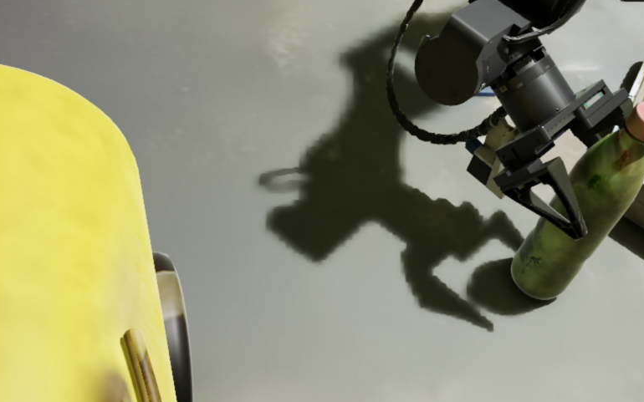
point-to-point distance the green bottle at (548, 247)–the spot at pixel (109, 134):
43.8 centimeters
point-to-point distance the spot at pixel (137, 229)–the spot at pixel (385, 200):
42.4 centimeters
point-to-point distance the spot at pixel (641, 167)–the spot at pixel (120, 63):
53.2 centimeters
point-to-point distance the spot at pixel (129, 10)–the spot at pixel (172, 201):
26.5 centimeters
camera depth of the spot at pixel (129, 10):
103.0 centimeters
the green bottle at (548, 247) distance to camera:
84.5 centimeters
the spot at pixel (641, 167) z distance from camera:
75.9 centimeters
